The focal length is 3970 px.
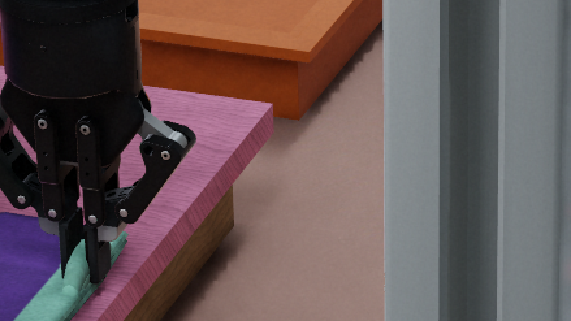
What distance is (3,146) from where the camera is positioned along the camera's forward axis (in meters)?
2.204

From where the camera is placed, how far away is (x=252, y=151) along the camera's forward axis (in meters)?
2.398

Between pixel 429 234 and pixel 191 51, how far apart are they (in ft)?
5.700

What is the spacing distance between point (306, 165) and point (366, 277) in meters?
0.152

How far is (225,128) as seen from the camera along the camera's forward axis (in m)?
2.393

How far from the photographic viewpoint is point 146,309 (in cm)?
232.0

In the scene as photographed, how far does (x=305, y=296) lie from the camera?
7.763ft

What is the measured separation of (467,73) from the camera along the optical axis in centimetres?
83.9

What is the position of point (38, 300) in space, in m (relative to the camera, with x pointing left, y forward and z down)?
(0.136, 2.191, 0.078)

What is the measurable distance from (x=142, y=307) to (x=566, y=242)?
1481mm

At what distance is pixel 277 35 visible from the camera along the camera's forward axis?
2.552 meters

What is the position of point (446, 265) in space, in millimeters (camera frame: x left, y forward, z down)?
(-35, 850, 23)

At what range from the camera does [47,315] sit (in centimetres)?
217.7

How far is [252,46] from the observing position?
2.543 metres

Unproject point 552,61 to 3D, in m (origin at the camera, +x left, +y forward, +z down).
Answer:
(-0.055, 0.818, -0.020)
